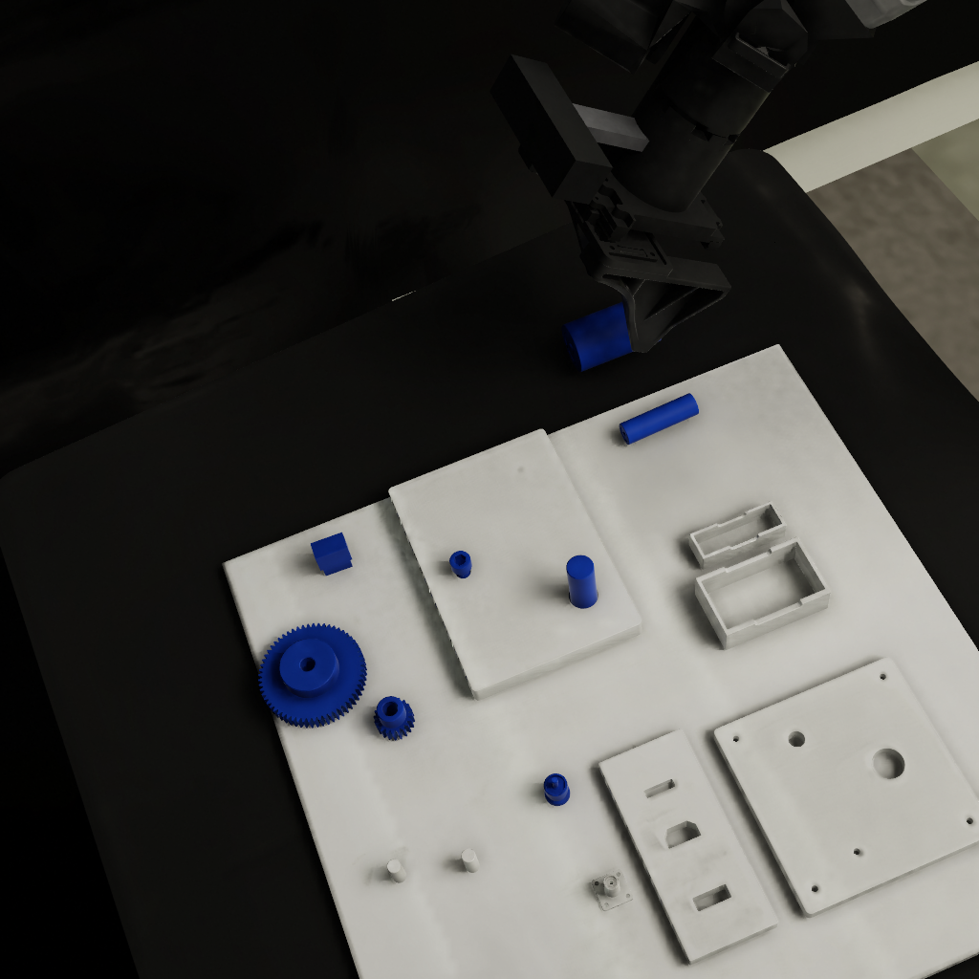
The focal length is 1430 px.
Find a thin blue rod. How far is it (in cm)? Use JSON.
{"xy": [681, 413], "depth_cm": 90.0}
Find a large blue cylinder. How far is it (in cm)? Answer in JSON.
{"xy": [583, 336], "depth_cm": 92.3}
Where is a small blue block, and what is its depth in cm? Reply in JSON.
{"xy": [334, 556], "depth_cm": 86.5}
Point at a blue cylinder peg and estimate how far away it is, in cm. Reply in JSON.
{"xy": [581, 581], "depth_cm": 80.8}
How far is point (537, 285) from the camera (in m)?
0.991
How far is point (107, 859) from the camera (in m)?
0.810
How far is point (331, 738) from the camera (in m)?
0.826
